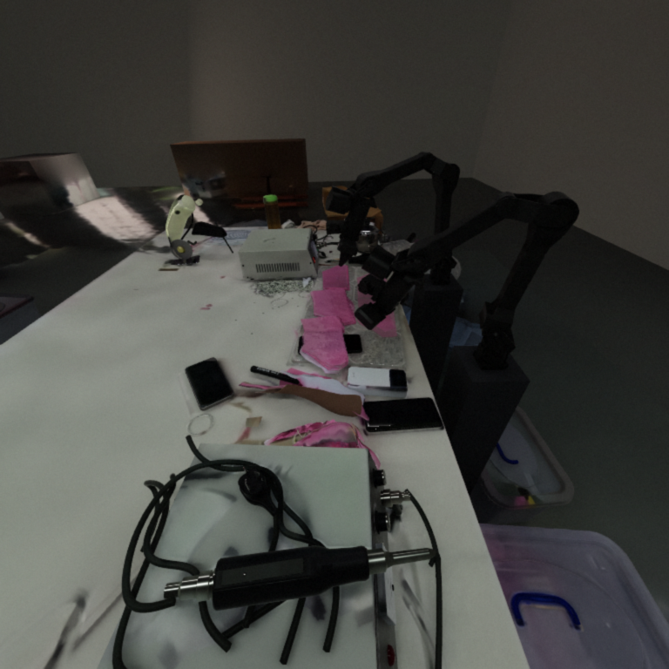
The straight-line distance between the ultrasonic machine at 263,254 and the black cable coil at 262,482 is 89.6 cm.
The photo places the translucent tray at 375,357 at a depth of 77.9 cm.
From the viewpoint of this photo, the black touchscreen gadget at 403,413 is 63.3 cm away.
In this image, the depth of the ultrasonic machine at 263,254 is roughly 110.9 cm.
